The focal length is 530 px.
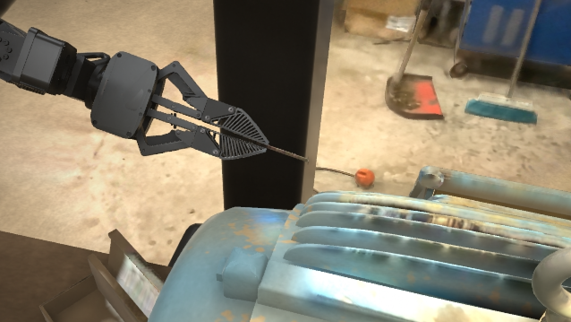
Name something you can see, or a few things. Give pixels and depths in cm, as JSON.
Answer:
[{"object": "dustpan", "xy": [403, 88], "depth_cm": 241.4}, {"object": "orange plug", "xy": [368, 176], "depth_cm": 193.3}]

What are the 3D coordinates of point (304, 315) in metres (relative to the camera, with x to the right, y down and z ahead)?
(0.010, 0.079, 0.272)

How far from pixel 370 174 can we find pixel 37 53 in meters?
1.612

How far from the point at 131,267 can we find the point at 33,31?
0.882ft

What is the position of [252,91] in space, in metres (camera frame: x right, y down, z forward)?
(-0.050, -0.105, 0.810)

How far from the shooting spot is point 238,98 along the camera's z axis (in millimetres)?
825

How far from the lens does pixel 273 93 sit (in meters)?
0.803

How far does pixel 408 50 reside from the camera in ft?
7.296

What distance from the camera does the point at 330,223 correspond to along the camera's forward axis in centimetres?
31.8

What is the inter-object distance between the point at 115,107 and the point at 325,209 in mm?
275

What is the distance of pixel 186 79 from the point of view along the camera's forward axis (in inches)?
21.16

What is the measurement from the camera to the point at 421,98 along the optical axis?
236.4cm

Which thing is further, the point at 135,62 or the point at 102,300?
the point at 102,300

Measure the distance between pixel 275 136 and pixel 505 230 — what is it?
1.870ft

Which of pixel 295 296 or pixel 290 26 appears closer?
pixel 295 296

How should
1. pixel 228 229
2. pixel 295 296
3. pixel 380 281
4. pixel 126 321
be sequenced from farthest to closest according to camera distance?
pixel 126 321 → pixel 228 229 → pixel 380 281 → pixel 295 296

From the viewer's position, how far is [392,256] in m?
0.279

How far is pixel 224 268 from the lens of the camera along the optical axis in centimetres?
27.3
